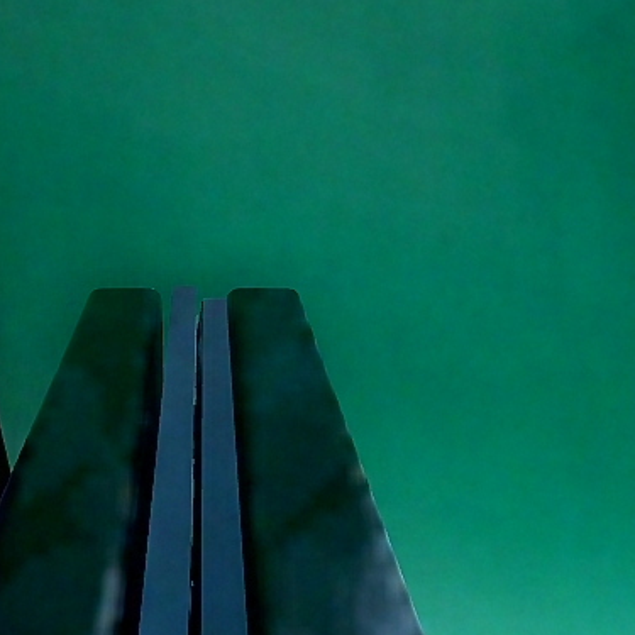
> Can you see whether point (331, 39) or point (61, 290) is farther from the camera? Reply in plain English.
Point (331, 39) is further.
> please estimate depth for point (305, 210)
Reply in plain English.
The camera is 145 mm from point (305, 210).
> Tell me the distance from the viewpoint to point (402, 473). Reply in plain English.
It's about 156 mm away.
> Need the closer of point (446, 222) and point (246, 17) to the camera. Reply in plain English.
Point (246, 17) is closer.
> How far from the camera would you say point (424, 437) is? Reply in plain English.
Roughly 159 mm from the viewpoint.
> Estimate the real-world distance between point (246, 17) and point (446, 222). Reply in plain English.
43 mm or so.
